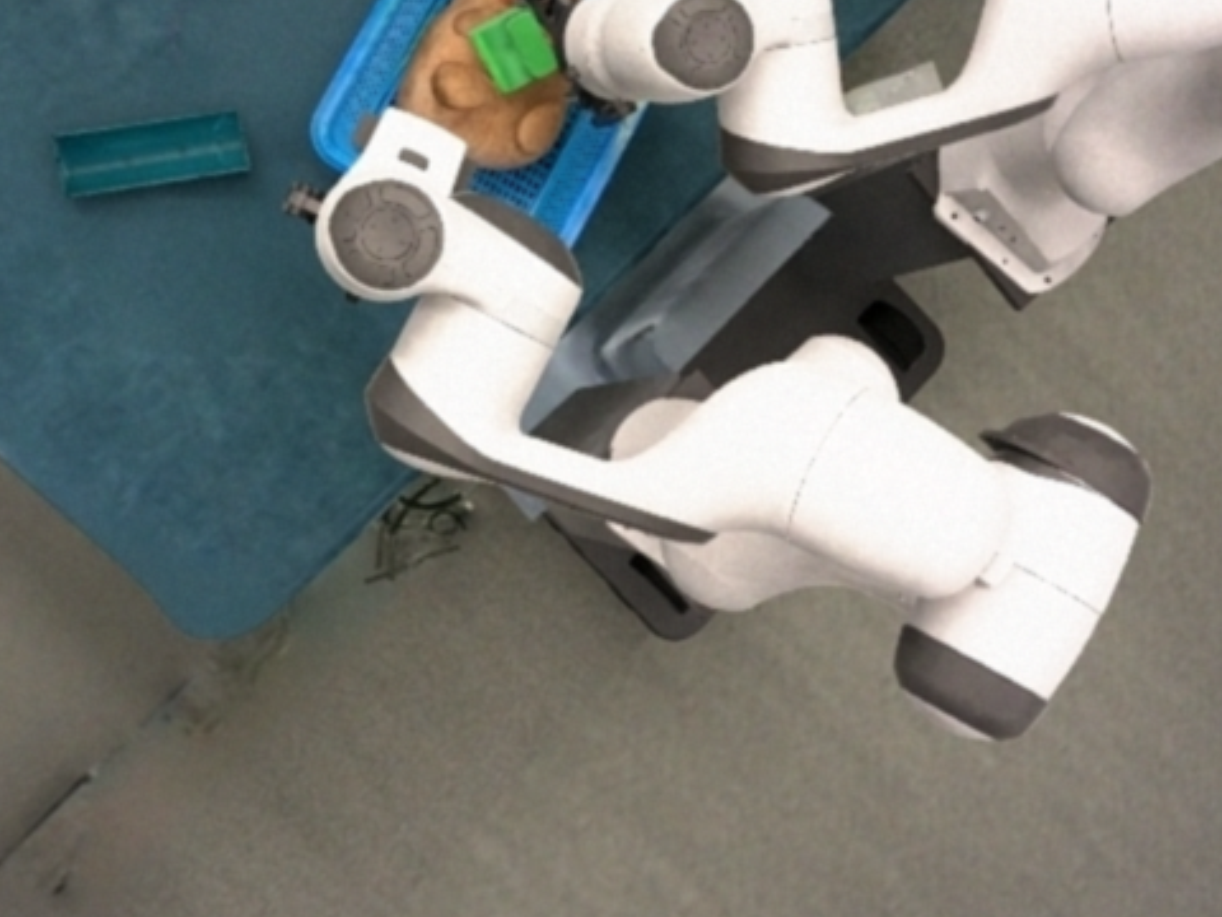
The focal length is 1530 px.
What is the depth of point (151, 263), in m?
1.464
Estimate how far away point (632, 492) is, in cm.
95.3
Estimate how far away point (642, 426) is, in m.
1.542
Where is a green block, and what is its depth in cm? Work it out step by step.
Position in the image: (510, 49)
Endpoints: (496, 15), (531, 80)
Apparent size = √((531 − 496)² + (80 − 15)²) = 74 px
Physical size ≈ 6.7 cm
Depth = focal length × physical size / apparent size = 1530 × 6.7 / 74 = 138.5 cm
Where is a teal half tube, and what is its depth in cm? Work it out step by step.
Position in the image: (87, 149)
Endpoints: (58, 166), (244, 137)
Apparent size = √((244 − 58)² + (166 − 137)²) = 188 px
Physical size ≈ 17.2 cm
Depth = focal length × physical size / apparent size = 1530 × 17.2 / 188 = 140.0 cm
